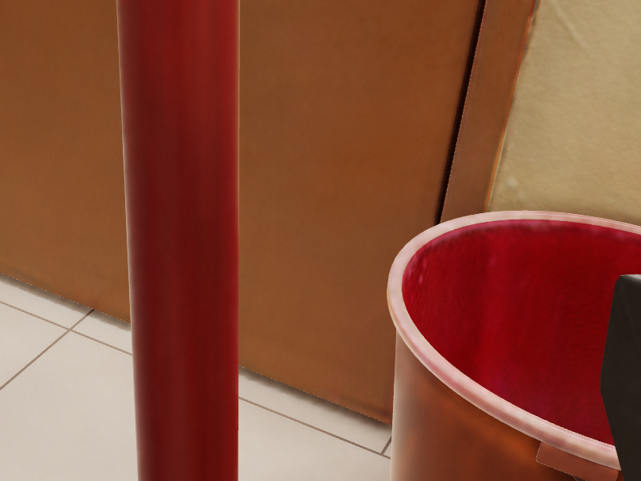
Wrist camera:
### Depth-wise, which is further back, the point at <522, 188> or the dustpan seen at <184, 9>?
the point at <522, 188>

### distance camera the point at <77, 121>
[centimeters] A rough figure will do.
about 106 cm

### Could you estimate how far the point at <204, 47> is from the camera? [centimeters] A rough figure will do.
about 16 cm

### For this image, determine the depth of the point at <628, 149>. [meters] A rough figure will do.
about 0.83 m

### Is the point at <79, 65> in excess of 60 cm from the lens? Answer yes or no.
yes

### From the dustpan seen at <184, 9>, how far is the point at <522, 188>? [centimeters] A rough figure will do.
about 75 cm

